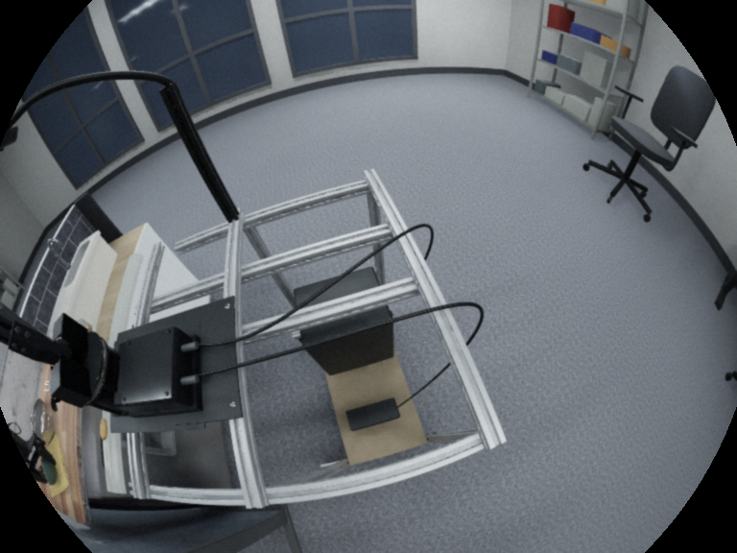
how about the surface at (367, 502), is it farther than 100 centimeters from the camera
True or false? false
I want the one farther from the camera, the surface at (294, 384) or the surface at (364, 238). the surface at (294, 384)
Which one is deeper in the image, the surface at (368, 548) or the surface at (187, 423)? the surface at (368, 548)
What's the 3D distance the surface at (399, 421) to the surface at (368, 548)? 44.9 centimeters
